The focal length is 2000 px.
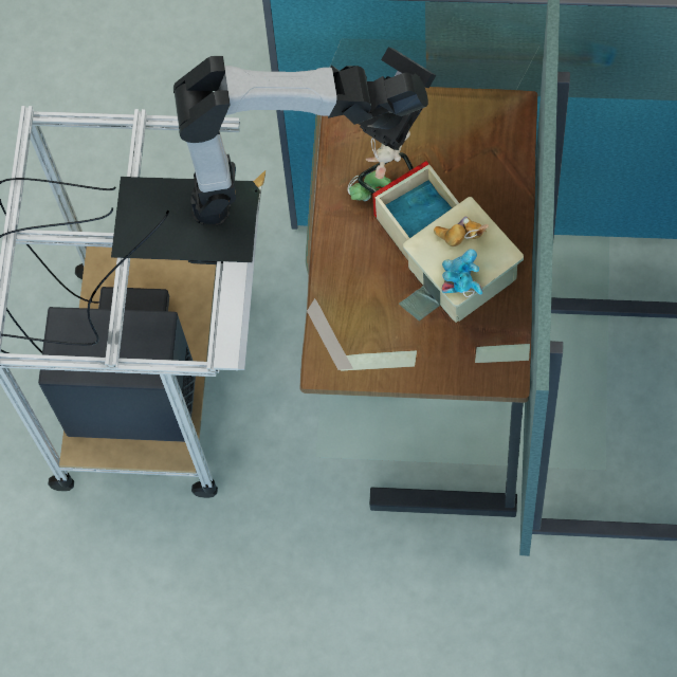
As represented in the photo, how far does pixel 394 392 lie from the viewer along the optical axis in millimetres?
3430

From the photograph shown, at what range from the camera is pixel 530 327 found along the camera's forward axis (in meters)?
3.461

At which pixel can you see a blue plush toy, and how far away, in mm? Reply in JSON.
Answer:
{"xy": [454, 268], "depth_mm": 3370}

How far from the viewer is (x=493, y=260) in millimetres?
3402

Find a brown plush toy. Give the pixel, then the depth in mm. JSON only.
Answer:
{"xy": [459, 230], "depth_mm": 3393}

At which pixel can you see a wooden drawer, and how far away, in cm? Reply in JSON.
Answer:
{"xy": [385, 216], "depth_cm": 348.8}

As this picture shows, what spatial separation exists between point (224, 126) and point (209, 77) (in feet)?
1.570

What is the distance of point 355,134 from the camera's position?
3.623m

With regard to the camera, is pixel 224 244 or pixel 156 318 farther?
pixel 156 318

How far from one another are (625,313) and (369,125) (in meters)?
1.134

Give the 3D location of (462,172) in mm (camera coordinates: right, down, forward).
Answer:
(223, -297, 3582)

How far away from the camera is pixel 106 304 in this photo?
408.4 centimetres

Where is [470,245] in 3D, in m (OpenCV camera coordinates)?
(0.225, -0.158, 3.415)

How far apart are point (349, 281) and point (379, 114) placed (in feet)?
1.208

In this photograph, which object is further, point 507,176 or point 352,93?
point 507,176

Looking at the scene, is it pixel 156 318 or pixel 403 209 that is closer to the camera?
pixel 403 209

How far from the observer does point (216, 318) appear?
3478mm

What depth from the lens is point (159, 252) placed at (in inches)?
138.53

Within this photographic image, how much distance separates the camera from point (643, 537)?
403.6 cm

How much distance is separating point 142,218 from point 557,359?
0.825m
